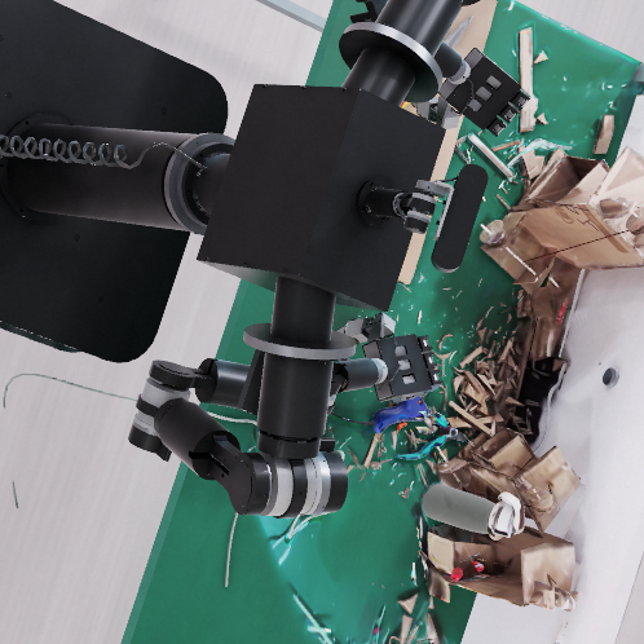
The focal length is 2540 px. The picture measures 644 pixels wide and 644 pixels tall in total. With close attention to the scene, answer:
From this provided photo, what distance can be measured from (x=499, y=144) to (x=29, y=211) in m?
0.877

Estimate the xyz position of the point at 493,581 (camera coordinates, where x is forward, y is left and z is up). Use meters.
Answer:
(4.592, -0.310, -0.469)

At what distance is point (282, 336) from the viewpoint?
146.09 inches

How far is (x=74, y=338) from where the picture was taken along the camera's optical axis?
180.12 inches

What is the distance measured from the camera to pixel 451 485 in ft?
15.340

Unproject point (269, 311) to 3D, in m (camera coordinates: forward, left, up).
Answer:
(4.417, 0.091, 0.019)

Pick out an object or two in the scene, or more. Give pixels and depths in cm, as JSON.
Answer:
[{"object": "grey water bottle", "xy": [442, 508], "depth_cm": 460.3}, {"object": "brown cardboard model", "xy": [589, 207], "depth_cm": 448.2}, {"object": "blue glue gun", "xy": [388, 414], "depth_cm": 455.1}]

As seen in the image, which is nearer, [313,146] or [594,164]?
[313,146]

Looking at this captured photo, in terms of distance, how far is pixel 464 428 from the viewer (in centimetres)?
469.2

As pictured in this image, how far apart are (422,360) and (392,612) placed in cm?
54.4

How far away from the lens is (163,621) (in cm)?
435.4

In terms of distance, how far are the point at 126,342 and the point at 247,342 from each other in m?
0.955

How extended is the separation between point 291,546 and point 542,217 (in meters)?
0.755

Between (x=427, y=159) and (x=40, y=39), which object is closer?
(x=427, y=159)

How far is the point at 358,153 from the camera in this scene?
3.662 metres

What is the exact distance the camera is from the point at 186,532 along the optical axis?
4.363 metres

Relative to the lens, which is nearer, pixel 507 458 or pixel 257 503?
pixel 257 503

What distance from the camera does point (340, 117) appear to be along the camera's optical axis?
3.667 meters
